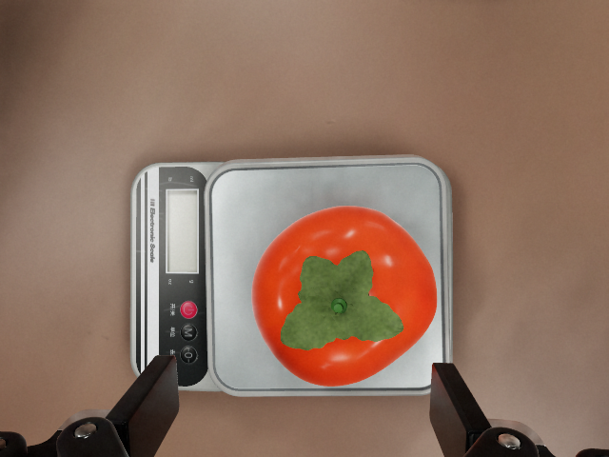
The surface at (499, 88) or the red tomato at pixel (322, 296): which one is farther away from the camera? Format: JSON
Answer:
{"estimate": "surface at (499, 88)"}
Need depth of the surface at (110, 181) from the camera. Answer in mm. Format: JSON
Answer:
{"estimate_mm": 296}
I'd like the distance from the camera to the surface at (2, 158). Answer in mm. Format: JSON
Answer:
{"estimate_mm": 298}
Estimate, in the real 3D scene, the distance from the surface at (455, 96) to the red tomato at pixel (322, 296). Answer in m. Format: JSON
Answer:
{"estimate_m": 0.183}
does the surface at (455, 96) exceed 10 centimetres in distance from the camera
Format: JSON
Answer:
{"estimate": true}
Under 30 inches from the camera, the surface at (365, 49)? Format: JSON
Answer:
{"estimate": true}
